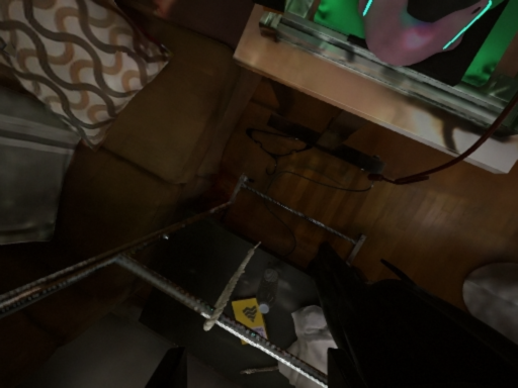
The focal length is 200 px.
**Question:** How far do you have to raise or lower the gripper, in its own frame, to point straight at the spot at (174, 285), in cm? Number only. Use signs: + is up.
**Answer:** -8.2

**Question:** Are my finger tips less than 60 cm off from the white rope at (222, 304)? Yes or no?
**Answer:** Yes

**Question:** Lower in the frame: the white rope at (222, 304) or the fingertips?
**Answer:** The fingertips

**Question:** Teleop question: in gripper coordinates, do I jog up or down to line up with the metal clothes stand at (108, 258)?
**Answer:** down

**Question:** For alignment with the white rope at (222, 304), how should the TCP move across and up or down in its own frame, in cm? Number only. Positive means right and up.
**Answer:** (-6.4, -10.9)

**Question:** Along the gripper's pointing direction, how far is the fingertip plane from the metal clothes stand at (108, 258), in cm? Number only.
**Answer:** 26.9

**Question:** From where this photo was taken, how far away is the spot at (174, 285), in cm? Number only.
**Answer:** 36.9

